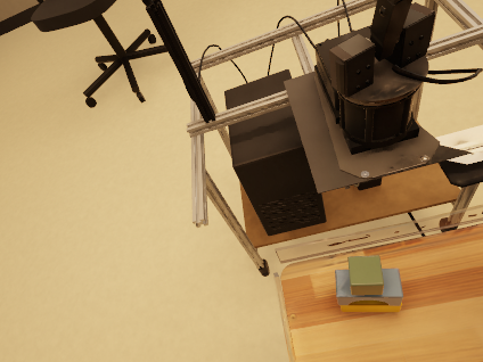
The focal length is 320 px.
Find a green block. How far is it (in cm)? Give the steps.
Position in the image: (361, 272)
Opposite edges: (364, 256), (366, 294)
Size in pixels = √((366 - 364)² + (294 - 256)²) = 38 px
Real size ≈ 3.6 cm
Depth = focal length × real size / size in pixels = 320 × 3.6 / 38 = 30.3 cm
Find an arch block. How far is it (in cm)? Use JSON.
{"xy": [391, 291], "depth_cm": 30.2}
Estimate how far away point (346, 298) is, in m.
0.317
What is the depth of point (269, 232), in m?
0.847
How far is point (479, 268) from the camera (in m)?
0.343
